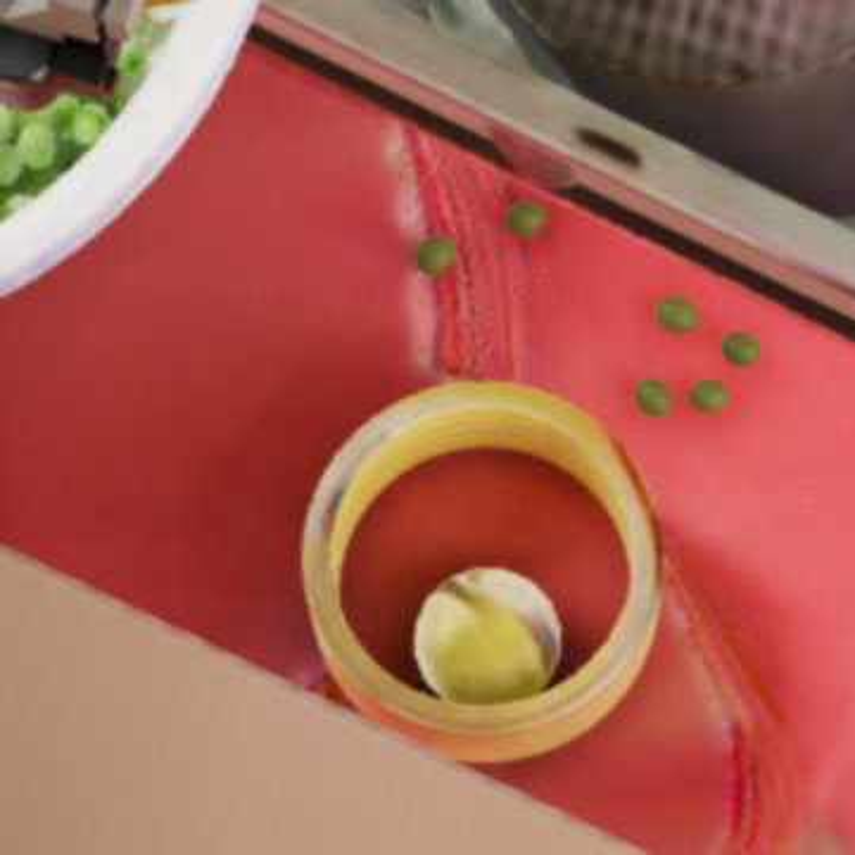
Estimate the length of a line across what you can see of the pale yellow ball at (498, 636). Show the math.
Real size ≈ 3.7 cm
Edges: (416, 636), (559, 636)
Size in the image = 559 − 416 = 143 px
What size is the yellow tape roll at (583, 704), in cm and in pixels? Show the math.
Real size ≈ 9.8 cm
Edges: (482, 380), (482, 762)
Size in the image = 762 − 380 = 382 px
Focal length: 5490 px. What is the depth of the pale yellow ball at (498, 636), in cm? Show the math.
Depth = focal length × real size / size in the image = 5490 × 3.7 / 143 = 142.0 cm
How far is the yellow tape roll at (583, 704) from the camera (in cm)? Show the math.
Depth = focal length × real size / size in the image = 5490 × 9.8 / 382 = 140.8 cm
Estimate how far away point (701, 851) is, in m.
1.415
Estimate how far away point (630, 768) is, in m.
1.419
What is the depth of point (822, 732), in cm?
142.3
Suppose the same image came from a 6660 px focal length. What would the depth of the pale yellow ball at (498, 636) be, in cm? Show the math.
Depth = focal length × real size / size in the image = 6660 × 3.7 / 143 = 172.3 cm
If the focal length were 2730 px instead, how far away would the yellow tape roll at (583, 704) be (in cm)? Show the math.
Depth = focal length × real size / size in the image = 2730 × 9.8 / 382 = 70.0 cm
